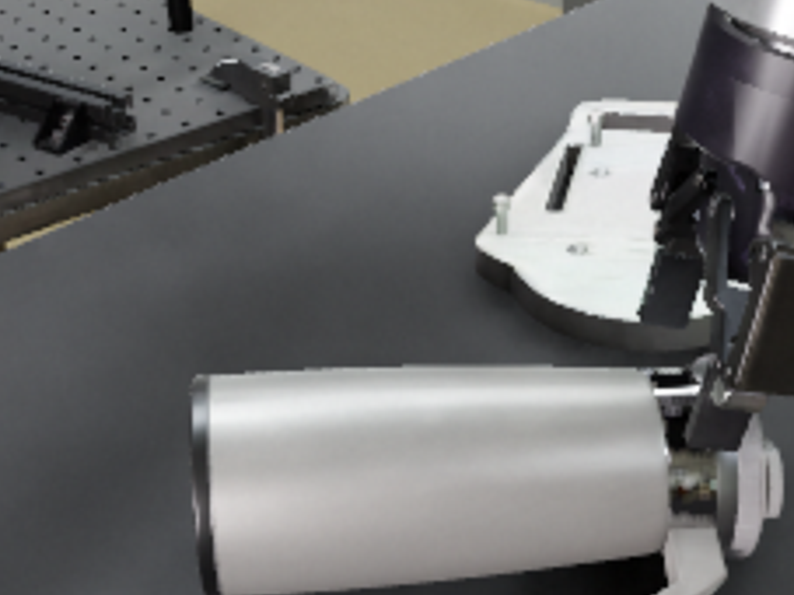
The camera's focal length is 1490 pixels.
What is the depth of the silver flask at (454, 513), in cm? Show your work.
Physical span: about 22.4 cm
Edge pixels: (193, 516), (737, 511)
Span in the image = sqrt((737 - 193)^2 + (516 - 511)^2) = 544 px
Depth = focal length * physical span / span in the image = 1490 * 22.4 / 544 = 61.4 cm
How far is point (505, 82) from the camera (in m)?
1.12
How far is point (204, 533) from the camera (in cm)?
60.4
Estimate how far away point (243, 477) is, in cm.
60.3
